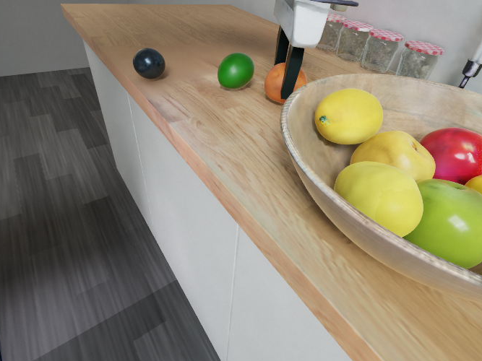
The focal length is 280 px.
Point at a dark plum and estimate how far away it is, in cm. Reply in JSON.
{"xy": [151, 58], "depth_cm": 51.1}
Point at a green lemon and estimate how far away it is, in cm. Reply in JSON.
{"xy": [235, 71], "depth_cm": 51.6}
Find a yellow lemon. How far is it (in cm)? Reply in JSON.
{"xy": [338, 115], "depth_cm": 28.7}
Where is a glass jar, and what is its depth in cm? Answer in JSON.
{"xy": [349, 46], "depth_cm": 78.3}
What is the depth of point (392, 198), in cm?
19.7
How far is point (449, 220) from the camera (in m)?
0.21
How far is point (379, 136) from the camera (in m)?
0.29
